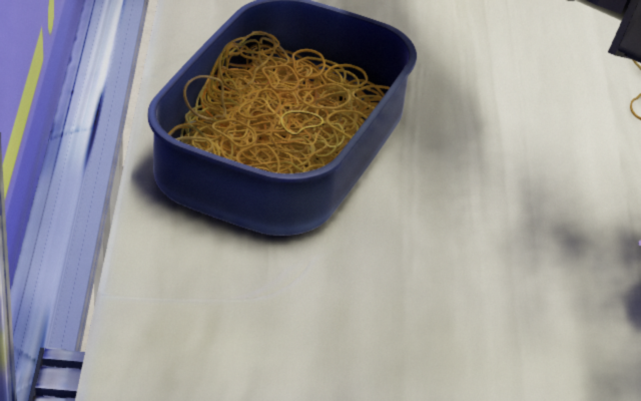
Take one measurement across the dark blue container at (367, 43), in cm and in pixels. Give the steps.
True size ≈ 18.2 cm
Edge pixels: (172, 78), (381, 147)
Size in pixels = √((381 − 172)² + (147 − 78)²) = 220 px
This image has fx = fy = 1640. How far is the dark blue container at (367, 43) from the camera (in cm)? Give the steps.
Depth = focal length × true size / size in pixels = 1640 × 18.2 / 220 = 135.7 cm
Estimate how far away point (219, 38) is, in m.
1.40
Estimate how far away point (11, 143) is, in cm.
125.9
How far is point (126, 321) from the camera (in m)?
1.21
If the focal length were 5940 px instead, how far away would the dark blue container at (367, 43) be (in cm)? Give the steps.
Depth = focal length × true size / size in pixels = 5940 × 18.2 / 220 = 491.4 cm
